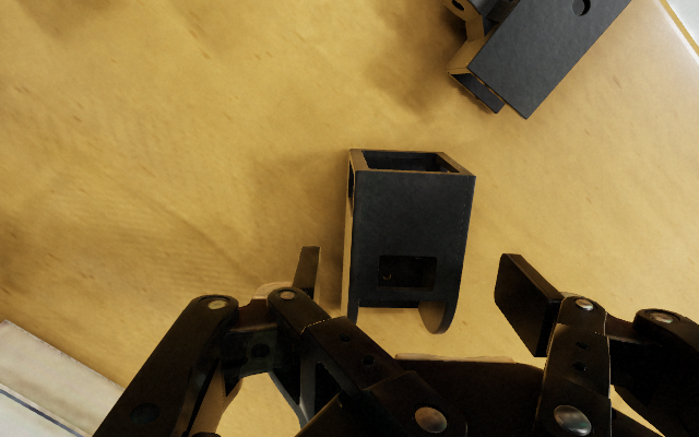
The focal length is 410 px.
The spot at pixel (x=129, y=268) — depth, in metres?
About 0.202m from the camera.
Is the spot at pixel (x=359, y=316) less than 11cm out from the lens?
Nope.
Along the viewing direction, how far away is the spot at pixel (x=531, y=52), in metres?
Close to 0.145m.
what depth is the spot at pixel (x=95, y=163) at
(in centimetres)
That's 18.5cm.
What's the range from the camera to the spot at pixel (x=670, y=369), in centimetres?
Roughly 10.6cm.
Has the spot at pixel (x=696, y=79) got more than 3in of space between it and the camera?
Yep.
